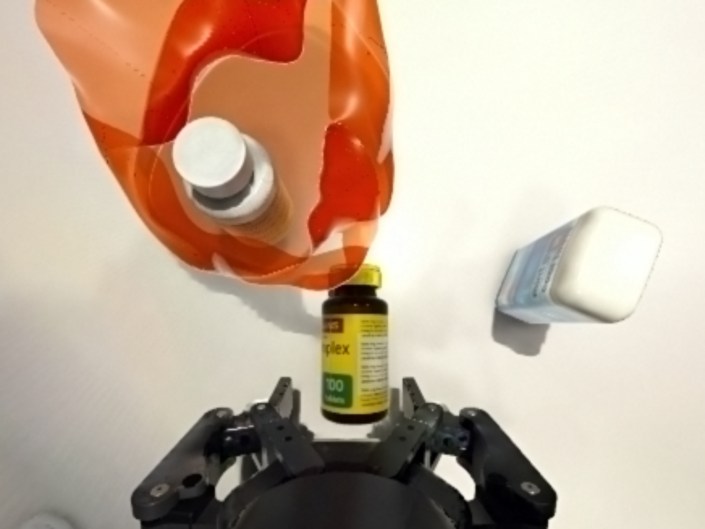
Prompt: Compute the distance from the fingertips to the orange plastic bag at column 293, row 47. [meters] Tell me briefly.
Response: About 0.243 metres.

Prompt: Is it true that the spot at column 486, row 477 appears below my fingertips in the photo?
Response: Yes.

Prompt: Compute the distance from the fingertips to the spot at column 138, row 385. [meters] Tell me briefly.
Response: About 0.177 metres.

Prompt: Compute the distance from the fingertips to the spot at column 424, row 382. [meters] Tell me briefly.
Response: About 0.075 metres.

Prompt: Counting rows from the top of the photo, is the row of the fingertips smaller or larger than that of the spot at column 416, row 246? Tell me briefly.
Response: The row number is larger for the fingertips.

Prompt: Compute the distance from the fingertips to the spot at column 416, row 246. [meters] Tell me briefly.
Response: About 0.129 metres.

